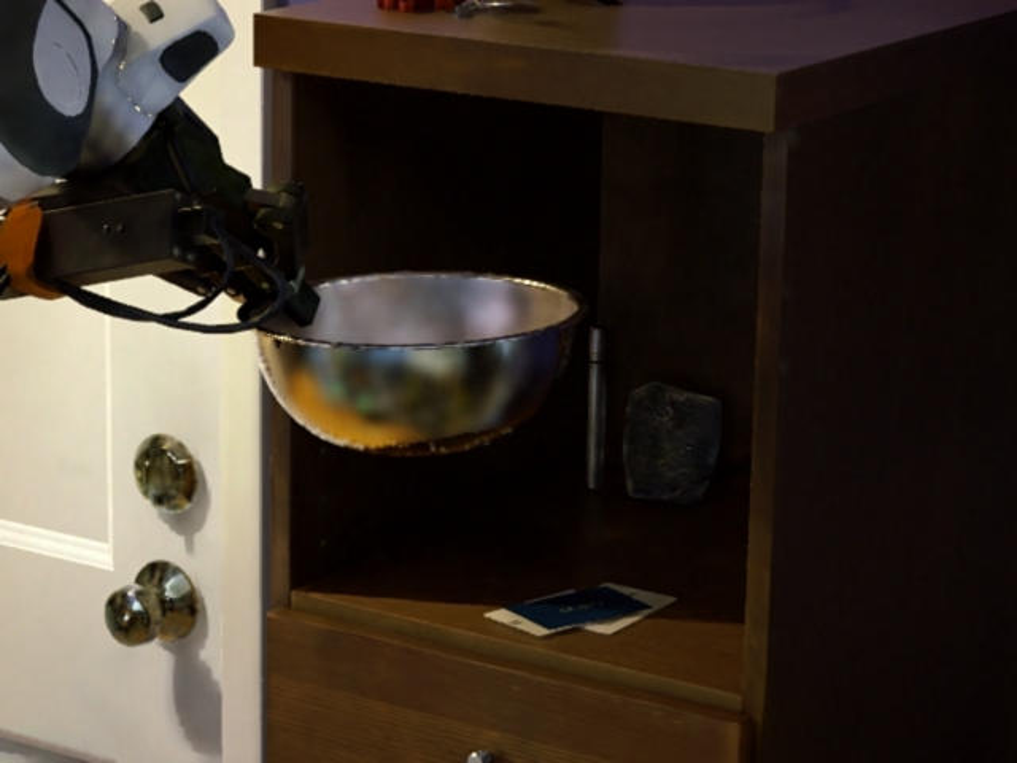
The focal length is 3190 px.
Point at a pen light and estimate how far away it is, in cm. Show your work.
Position in the image: (599, 395)
Edges: (594, 487), (599, 324)
Size in pixels = sqrt((599 - 594)**2 + (487 - 324)**2) = 163 px
Actual size ~ 12.2 cm
Distance = focal length * actual size / size in pixels = 3190 * 12.2 / 163 = 238.8 cm
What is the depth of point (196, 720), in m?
2.70
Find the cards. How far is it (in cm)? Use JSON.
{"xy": [544, 615], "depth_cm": 203.2}
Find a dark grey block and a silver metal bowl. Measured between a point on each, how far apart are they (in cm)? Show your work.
Dark grey block: at (661, 466), depth ~ 228.8 cm
Silver metal bowl: at (363, 336), depth ~ 186.3 cm
Gap across the image ~ 21.3 cm
Depth gap = 228.8 - 186.3 = 42.5 cm
Distance = sqrt(gap across the image**2 + depth gap**2) = sqrt(21.3**2 + 42.5**2) = 47.5 cm
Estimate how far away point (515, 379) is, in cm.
172.0
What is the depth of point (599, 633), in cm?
201.4
